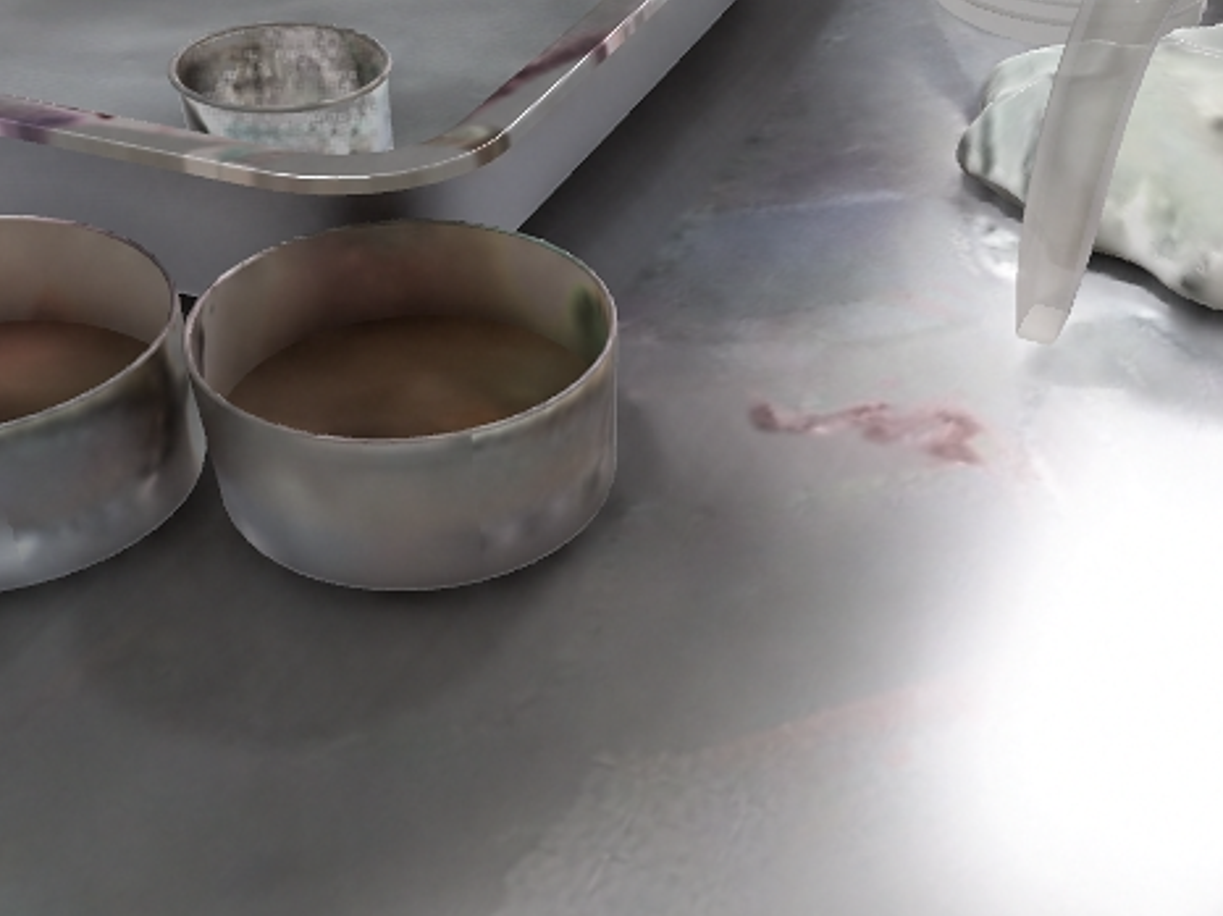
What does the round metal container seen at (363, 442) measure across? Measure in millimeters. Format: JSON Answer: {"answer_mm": 61}
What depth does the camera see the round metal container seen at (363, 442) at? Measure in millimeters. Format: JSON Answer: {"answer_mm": 228}
